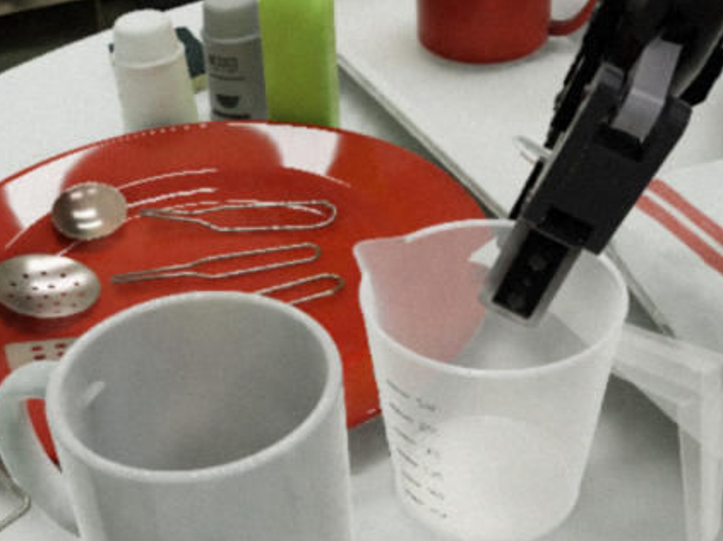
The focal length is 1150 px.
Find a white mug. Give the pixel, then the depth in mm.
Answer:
[179,427], 372 mm

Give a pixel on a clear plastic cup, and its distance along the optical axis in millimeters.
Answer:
(451, 411), 343 millimeters

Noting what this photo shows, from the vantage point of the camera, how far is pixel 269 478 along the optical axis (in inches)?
11.52

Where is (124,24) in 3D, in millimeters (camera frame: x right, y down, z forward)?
(-121, -125, 592)

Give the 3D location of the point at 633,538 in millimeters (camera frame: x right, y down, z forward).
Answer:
(92, 90, 386)

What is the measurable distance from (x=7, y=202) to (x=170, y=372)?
229 millimetres

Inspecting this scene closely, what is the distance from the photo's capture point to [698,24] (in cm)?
30.9

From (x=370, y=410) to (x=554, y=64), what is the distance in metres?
0.34

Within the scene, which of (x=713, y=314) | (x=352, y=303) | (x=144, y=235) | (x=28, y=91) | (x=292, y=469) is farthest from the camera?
(x=28, y=91)

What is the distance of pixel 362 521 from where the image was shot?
0.40 metres

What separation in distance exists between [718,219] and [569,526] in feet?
0.57

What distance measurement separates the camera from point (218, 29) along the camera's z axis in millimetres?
613

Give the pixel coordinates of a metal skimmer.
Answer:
(16, 271)

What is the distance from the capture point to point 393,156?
0.57 m

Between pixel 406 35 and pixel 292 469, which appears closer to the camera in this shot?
pixel 292 469

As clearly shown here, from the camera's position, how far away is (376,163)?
56.6cm

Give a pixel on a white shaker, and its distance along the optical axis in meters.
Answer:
[148, 76], 0.594 meters

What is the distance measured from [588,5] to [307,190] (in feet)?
0.73

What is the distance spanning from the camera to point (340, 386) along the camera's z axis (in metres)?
0.31

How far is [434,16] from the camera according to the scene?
26.77 inches

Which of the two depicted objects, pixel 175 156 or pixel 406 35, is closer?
pixel 175 156
